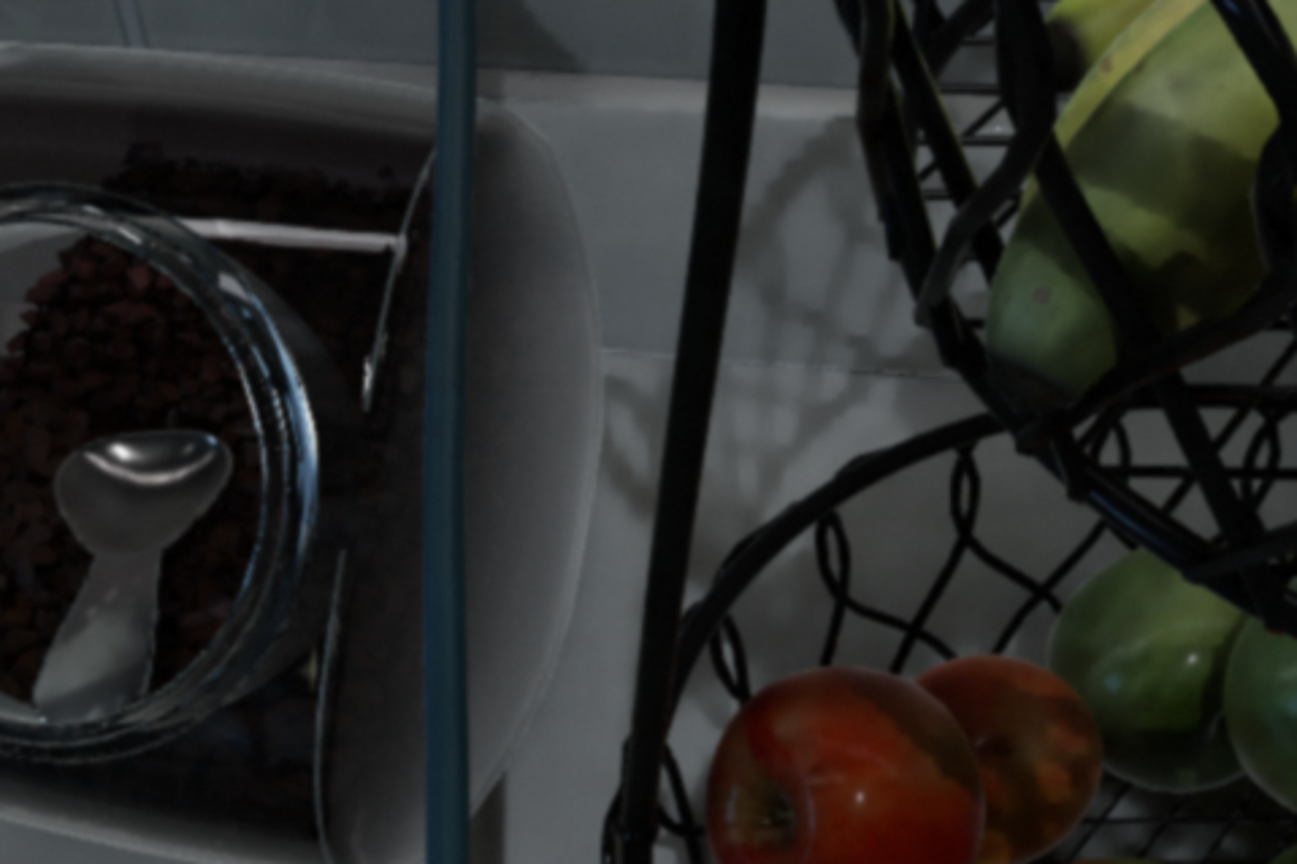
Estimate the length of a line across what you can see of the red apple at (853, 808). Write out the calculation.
Physical span ≈ 6.5 cm
Endpoints: (704, 808), (984, 808)
Span in pixels = 984 - 704 = 280 px
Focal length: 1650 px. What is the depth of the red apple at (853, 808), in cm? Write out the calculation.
Distance = focal length × physical span / span in pixels = 1650 × 6.5 / 280 = 38.3 cm
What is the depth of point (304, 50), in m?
0.57
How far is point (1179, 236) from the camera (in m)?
0.16
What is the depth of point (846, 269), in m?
0.58
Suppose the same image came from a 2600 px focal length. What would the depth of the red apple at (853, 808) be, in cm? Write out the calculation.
Distance = focal length × physical span / span in pixels = 2600 × 6.5 / 280 = 60.4 cm
